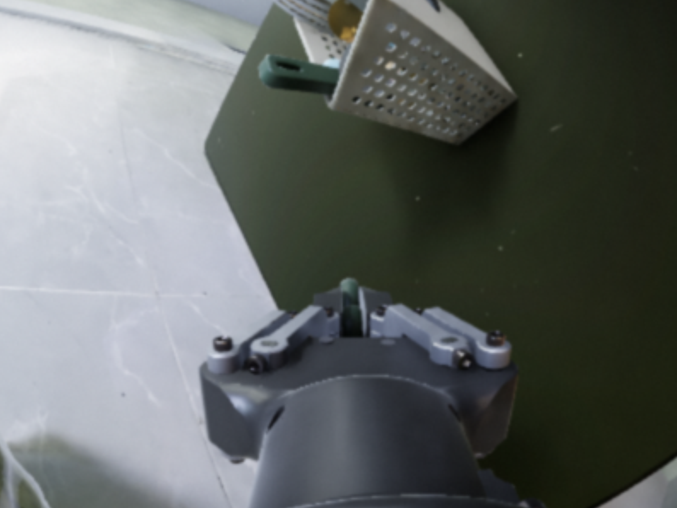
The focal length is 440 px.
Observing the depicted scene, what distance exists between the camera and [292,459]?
0.229 ft

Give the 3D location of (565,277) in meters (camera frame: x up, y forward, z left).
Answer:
(-0.017, 0.266, -0.151)

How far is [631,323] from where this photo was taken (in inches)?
9.03

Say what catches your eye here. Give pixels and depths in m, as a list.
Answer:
- perforated utensil holder (476,67): 0.245 m
- green handled kitchen knife (302,80): 0.216 m

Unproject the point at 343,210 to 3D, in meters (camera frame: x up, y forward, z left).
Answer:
(0.043, 0.429, -0.005)

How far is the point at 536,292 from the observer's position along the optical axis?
28.1 cm

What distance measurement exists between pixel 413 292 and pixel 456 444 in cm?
28.9

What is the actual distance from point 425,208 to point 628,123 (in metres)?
0.18

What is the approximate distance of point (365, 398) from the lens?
0.08 meters

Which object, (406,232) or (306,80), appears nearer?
(306,80)

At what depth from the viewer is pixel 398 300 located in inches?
14.68

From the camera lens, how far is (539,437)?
0.881ft

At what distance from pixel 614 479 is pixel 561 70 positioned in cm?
28.3

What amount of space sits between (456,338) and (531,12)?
28.5cm

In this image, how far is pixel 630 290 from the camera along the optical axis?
23.2 centimetres

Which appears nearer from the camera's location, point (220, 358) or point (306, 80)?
point (220, 358)

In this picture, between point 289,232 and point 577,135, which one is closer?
point 577,135

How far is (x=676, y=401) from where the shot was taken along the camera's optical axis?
7.94 inches
